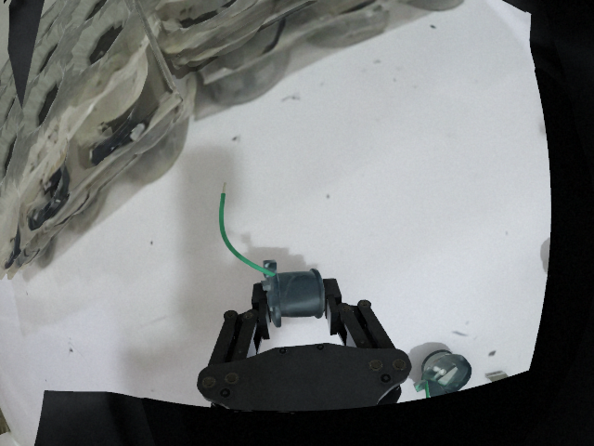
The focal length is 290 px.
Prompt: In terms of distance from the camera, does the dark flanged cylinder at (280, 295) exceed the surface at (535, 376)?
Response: yep

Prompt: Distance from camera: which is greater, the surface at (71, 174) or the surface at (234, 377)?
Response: the surface at (71, 174)

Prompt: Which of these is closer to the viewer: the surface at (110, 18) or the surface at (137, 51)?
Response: the surface at (137, 51)

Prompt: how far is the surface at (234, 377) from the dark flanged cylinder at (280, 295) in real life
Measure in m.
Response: 0.056 m

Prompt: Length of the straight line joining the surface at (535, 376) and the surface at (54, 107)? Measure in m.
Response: 0.413 m

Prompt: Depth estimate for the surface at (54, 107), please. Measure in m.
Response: 0.247 m

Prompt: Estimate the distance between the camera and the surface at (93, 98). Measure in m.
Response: 0.248 m

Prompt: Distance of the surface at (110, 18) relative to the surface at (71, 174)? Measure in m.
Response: 0.230 m

